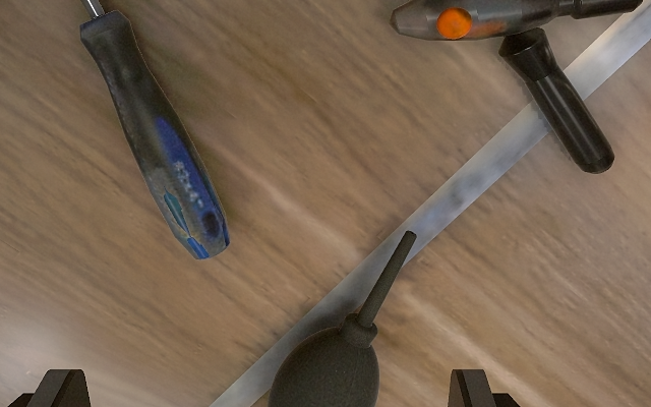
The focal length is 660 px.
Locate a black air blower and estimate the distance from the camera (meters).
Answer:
[319, 379], 0.320 meters

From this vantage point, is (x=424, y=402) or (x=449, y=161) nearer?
(x=449, y=161)

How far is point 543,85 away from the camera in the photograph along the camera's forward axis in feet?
0.938

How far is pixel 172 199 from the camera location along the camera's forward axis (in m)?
0.298

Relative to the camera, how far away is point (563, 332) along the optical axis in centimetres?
36.3

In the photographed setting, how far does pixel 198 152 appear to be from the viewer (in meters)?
0.317

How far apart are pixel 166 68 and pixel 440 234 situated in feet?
0.513

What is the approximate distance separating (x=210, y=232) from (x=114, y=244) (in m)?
0.063

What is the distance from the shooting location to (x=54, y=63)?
0.298 metres

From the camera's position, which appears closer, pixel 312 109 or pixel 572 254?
pixel 312 109

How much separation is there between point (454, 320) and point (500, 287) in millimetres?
31

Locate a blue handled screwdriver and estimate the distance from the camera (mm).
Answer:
[185,210], 301 mm

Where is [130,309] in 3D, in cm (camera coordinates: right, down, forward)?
(-10.5, 5.7, 35.5)

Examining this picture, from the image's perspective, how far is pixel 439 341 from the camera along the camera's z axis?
1.199ft

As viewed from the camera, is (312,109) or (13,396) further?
(13,396)

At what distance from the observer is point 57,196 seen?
32.7 cm

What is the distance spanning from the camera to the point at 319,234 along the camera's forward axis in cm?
33.7

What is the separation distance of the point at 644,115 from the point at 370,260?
149 millimetres

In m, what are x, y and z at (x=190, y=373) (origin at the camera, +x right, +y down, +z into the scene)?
(-0.076, 0.096, 0.374)
